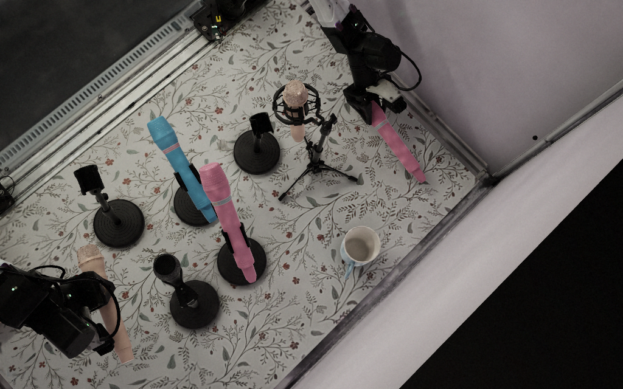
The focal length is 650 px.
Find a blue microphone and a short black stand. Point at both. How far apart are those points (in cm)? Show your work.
Blue microphone: at (168, 148), depth ≈ 128.1 cm
Short black stand: at (254, 160), depth ≈ 154.7 cm
Difference across the image ≈ 14.6 cm
Depth difference = 154.7 − 128.1 = 26.6 cm
Total distance = √(difference across the image² + depth difference²) = √(14.6² + 26.6²) = 30.3 cm
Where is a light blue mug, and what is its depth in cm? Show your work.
Position in the image: (361, 244)
Opposite edges: (345, 235), (366, 263)
Size in pixels = √((366 − 345)² + (263 − 235)²) = 35 px
Actual size ≈ 7.7 cm
Distance from the camera = focal length × actual size ÷ size in pixels = 650 × 7.7 ÷ 35 = 143.0 cm
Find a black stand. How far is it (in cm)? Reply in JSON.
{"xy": [122, 228], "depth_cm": 147.6}
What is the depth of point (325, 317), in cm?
149.1
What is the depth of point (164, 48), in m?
1.609
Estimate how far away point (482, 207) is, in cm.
144.3
